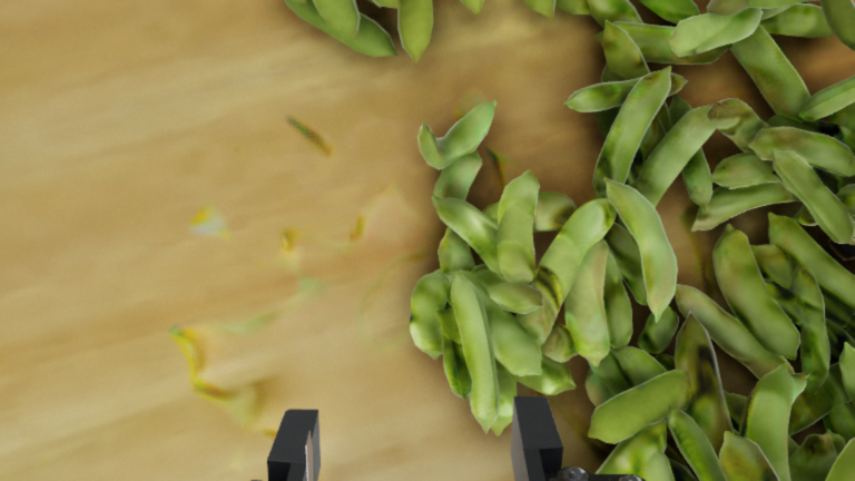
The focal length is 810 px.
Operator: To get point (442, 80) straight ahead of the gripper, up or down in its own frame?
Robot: up
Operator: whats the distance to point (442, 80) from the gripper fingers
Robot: 15.1 centimetres
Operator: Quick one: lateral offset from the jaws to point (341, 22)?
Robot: left by 2.6 centimetres
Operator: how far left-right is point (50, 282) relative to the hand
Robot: left by 12.4 centimetres
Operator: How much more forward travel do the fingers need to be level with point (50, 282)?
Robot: 9.7 centimetres
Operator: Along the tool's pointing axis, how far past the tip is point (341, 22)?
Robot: 12.3 centimetres
